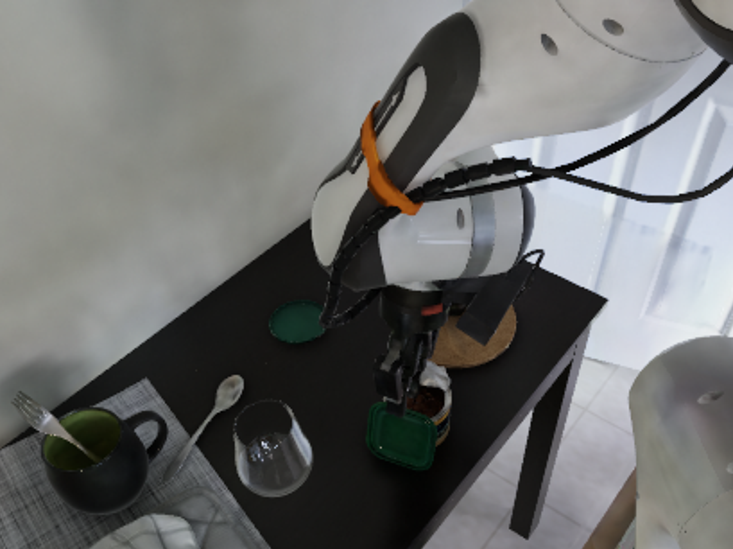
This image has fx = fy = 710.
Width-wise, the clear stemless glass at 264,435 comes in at 9.0cm.
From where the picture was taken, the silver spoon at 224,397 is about 95.9cm away.
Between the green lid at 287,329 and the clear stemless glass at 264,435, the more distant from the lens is the green lid.
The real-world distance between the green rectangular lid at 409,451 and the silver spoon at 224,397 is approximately 27.0cm.
